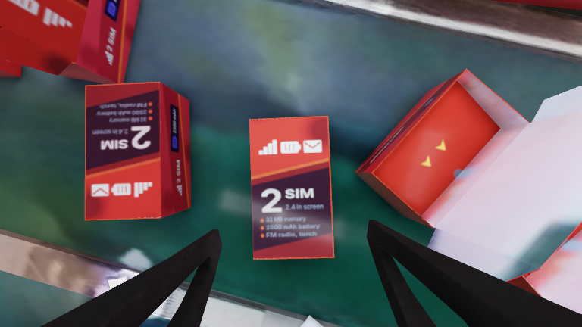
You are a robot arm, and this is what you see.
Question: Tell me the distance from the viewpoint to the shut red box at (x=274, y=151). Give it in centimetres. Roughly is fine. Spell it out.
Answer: Eighteen centimetres.

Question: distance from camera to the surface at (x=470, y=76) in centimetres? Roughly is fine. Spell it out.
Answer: Eighteen centimetres.

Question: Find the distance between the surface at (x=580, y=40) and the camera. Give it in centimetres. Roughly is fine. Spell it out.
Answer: Twenty-two centimetres.

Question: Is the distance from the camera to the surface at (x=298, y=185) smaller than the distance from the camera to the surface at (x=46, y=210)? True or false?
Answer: True.

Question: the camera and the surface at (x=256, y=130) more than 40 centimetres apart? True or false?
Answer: False.

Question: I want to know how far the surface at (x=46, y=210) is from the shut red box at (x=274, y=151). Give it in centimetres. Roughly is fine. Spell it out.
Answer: Thirty-two centimetres.

